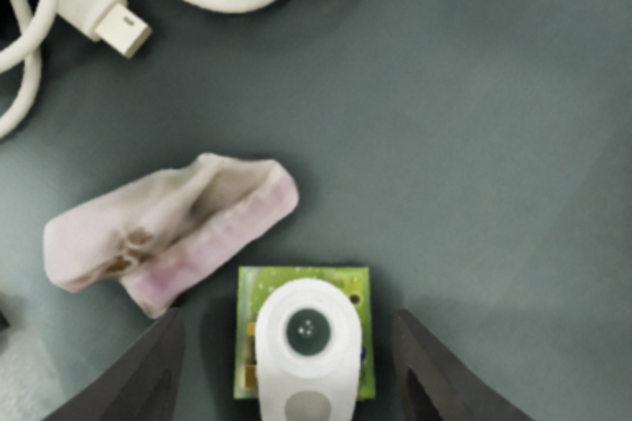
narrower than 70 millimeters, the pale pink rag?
Yes.
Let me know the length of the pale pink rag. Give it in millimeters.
Approx. 68 millimeters.
